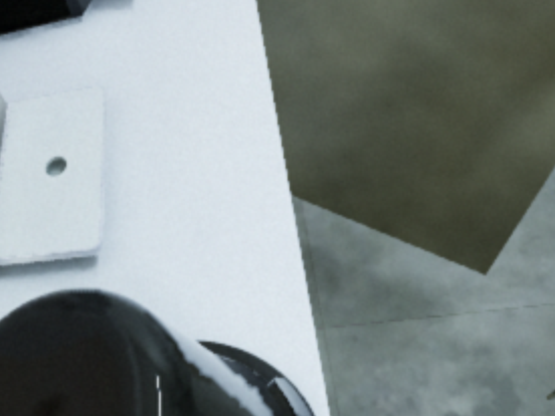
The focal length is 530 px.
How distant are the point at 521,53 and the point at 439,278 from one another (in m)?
0.64

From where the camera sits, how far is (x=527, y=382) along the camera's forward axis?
120.3 cm

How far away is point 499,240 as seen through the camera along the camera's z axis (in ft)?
3.60

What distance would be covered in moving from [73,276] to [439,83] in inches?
27.14

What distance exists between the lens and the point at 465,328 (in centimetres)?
127.8

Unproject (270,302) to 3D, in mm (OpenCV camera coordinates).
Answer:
(-7, 68, 379)

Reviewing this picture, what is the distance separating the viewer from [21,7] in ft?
1.83

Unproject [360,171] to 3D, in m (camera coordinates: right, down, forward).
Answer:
(0.148, -0.059, 1.149)

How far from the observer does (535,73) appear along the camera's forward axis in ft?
2.76

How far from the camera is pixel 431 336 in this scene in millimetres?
1267

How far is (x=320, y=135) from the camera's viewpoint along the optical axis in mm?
1131

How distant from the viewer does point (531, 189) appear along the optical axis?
38.62 inches

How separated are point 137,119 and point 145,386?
1.150 ft

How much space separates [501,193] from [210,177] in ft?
2.30
